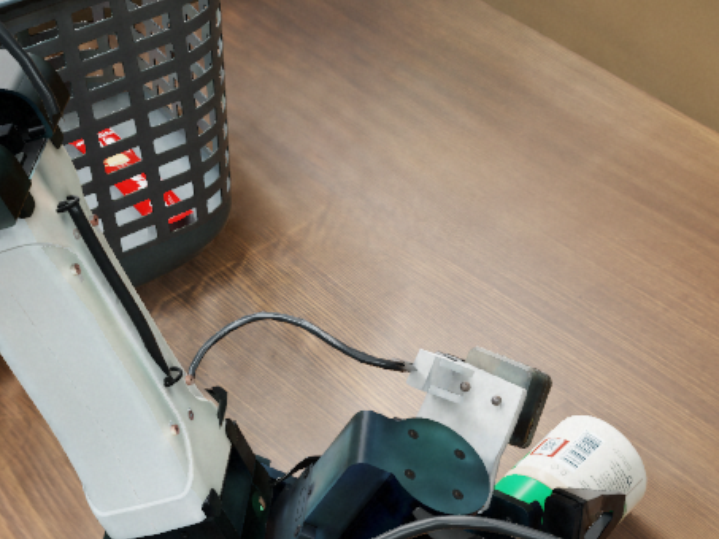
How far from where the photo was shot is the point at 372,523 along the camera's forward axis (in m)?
0.799

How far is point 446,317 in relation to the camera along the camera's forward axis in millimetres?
1200

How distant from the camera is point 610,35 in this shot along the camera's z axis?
1.405 meters

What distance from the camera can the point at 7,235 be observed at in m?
0.705

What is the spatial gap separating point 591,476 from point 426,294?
0.273 m

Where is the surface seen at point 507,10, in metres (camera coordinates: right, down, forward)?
(0.126, -0.222, 1.513)

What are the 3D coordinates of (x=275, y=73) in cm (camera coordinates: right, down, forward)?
(-6.9, -16.1, 147.1)

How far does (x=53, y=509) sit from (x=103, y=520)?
310 millimetres

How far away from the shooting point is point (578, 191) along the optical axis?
51.11 inches

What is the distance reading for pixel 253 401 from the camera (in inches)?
45.48

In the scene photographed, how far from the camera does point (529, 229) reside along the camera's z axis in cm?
126.8

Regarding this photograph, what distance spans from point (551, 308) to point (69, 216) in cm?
52.7

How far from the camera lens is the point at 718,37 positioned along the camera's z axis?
129.2 cm

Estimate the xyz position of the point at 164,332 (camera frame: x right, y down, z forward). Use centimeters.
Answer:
(-13.3, 4.3, 122.2)

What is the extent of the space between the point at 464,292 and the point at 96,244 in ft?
1.688

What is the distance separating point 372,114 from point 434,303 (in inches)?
9.68

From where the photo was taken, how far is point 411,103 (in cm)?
141.4
